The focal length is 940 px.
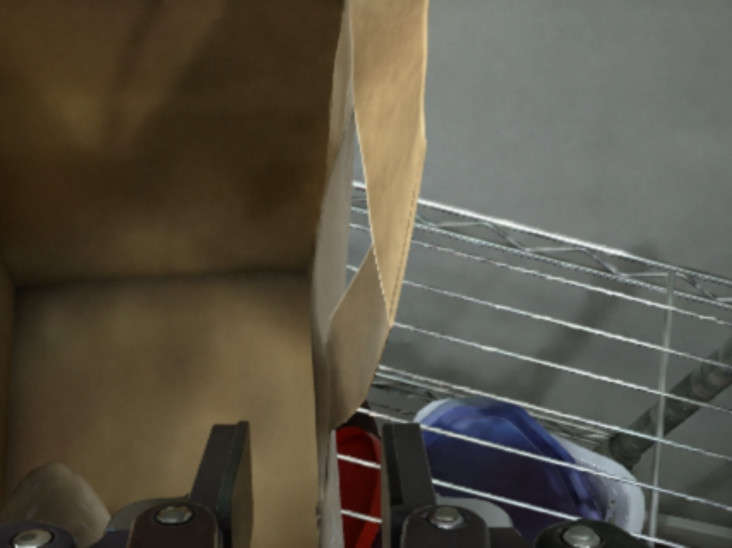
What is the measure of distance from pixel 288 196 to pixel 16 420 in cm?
19.5

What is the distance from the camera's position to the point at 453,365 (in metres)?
1.14

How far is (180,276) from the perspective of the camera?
569 mm

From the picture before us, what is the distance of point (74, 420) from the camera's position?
520 mm

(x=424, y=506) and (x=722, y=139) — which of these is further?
(x=722, y=139)

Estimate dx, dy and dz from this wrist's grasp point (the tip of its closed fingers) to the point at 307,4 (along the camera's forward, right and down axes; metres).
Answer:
(0.203, -0.015, -0.147)

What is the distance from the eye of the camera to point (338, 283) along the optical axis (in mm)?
228

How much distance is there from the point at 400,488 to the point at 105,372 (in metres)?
0.42

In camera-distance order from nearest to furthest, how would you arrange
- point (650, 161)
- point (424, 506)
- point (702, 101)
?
point (424, 506)
point (702, 101)
point (650, 161)

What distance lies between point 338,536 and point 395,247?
0.820 ft

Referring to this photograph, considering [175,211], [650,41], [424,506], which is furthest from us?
[650,41]

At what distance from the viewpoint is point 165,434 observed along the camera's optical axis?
523 millimetres

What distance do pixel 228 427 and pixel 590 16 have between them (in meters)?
0.52

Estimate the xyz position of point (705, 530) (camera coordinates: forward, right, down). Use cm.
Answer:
(147.9, 53.0, 40.0)

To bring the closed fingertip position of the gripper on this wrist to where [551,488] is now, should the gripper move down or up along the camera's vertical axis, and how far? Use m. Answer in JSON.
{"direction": "down", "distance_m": 0.128}

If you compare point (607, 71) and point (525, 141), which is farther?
point (525, 141)

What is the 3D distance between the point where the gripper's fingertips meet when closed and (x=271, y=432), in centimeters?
35.9

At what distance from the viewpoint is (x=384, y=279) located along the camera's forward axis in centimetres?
14.0

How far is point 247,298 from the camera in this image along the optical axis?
1.866 ft

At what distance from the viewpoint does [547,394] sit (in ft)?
3.81

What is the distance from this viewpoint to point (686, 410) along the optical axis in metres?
0.75

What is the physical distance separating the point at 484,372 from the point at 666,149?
1.550 feet

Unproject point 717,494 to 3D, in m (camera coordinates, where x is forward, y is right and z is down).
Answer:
(1.362, 0.505, 0.317)

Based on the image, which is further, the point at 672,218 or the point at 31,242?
the point at 672,218

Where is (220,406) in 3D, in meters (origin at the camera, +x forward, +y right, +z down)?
(0.535, -0.083, 0.076)

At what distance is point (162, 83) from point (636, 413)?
90.2 cm

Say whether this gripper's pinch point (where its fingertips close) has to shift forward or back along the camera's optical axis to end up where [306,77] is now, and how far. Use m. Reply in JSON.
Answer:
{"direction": "forward", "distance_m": 0.244}
